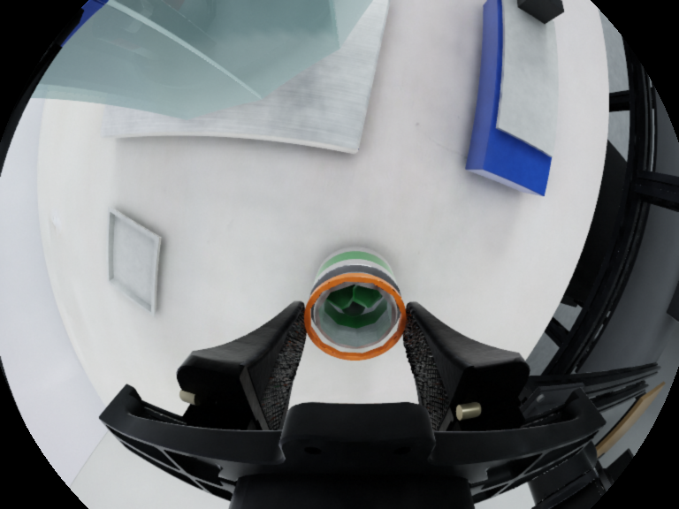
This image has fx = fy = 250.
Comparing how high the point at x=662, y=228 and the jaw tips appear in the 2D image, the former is higher.
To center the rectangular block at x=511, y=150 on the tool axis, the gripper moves 8.9 cm right and 9.2 cm up.
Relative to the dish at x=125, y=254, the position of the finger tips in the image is lower.
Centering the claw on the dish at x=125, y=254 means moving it 20.8 cm left and 1.7 cm up.
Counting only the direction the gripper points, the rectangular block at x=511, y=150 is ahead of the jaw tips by 1.9 cm.
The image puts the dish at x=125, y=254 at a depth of 16.7 cm.
